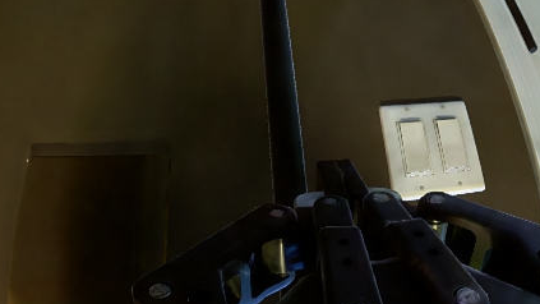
What's the vertical misalignment between the gripper heading and the surface at (183, 63), seen in the wrist cam? Reply in plain English.
You need 0.3 inches up.
Would the surface at (183, 63) remain out ahead of the end effector after it moves 8 inches forward?
yes
side-to-side offset of the surface at (183, 63) from fingertips
Reply in plain English.
5.3 inches to the left to line up with the surface at (183, 63).
Where does the surface at (460, 190) sit, left or right, with respect to the gripper? Reply in plain English.
My answer: right.
Operator check: the surface at (386, 84) left or right of TCP? Reply in plain English.
That's right.
Which one, up or down in the camera frame, makes the tool point straight at the surface at (460, 190)? Reply in plain English.
Move down in the image.
What is the depth gap between the gripper fingertips and the surface at (460, 190), along the approach direction only? Reply in plain English.
Still 7.1 inches.
